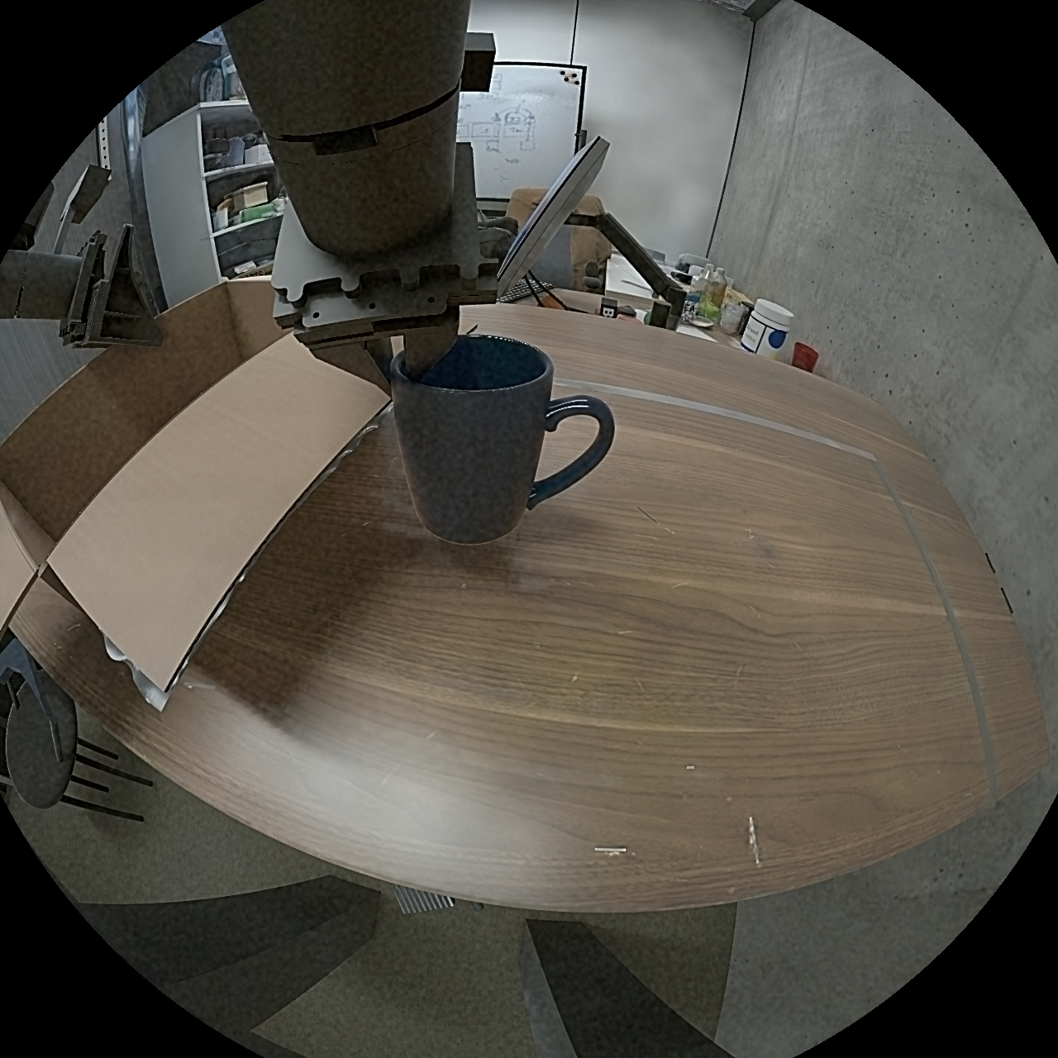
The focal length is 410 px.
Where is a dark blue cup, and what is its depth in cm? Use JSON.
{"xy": [453, 440], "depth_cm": 18.0}
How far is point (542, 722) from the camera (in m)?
0.210
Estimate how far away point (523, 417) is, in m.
0.183
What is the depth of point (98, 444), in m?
0.219
